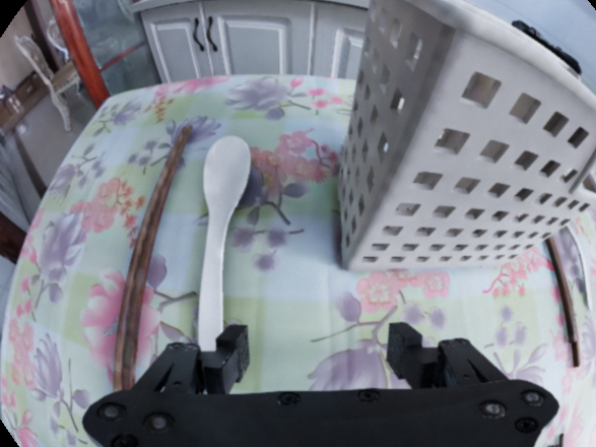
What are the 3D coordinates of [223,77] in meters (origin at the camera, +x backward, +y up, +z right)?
(-0.290, 0.198, -0.102)

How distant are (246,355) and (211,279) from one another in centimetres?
6.9

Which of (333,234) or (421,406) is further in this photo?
(333,234)

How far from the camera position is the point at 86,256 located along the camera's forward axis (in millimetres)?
162

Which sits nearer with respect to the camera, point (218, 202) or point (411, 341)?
point (411, 341)

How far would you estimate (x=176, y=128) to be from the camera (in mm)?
235

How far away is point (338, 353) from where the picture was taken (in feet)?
0.444

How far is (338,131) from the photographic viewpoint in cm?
23.2

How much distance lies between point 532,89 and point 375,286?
143 mm

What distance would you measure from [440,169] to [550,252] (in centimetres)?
24.5

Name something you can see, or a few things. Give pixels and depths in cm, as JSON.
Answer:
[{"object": "white spoon", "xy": [216, 177], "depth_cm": 19.0}, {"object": "cream utensil holder", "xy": [462, 211], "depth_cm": 9.0}, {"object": "brown chopstick", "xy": [130, 353], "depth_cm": 12.2}]

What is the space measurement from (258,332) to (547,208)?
7.05 inches

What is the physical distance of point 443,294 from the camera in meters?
0.153

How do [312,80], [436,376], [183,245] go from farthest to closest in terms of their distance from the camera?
[312,80], [183,245], [436,376]

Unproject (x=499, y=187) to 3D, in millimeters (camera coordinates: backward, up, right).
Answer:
(-98, 19, 103)

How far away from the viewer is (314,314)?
0.148 m

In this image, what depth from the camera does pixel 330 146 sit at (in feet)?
0.723

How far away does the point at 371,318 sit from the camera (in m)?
0.146
